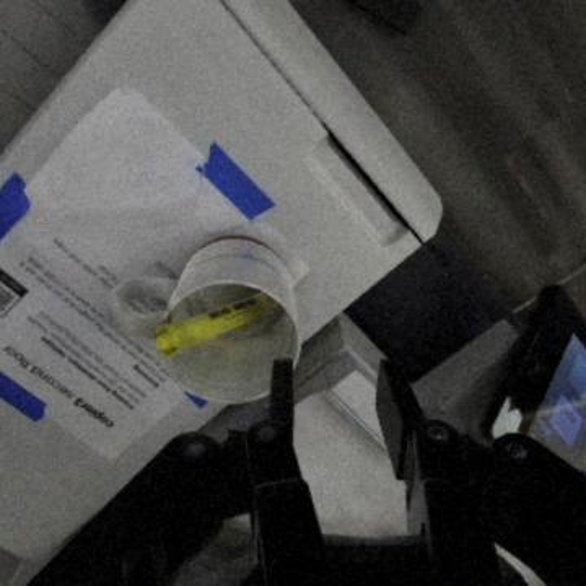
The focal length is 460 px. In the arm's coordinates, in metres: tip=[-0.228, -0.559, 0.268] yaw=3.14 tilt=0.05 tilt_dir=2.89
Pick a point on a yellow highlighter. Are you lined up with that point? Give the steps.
Yellow highlighter: at (249, 306)
Going straight down, the gripper lands at: (294, 226)
Error right in the image ~ -0.036 m
Error up in the image ~ -0.043 m
Image right, in the arm's axes = (cos(yaw), sin(yaw)) = (cos(3.14), sin(3.14)) = (-1.000, 0.002)
Image up, in the arm's axes = (-sin(yaw), cos(yaw)) = (-0.002, -1.000)
Move = error right * image right + error up * image up = -0.036 * (-1.000, 0.002) + (-0.043) * (-0.002, -1.000) = (0.036, 0.043) m
New position = tip + move = (-0.228, -0.559) + (0.036, 0.043) = (-0.192, -0.516) m
Length of the move = sqrt(0.036**2 + 0.043**2) = 0.056 m
Lined up (within 0.02 m)? 0.056 >= 0.02, so no
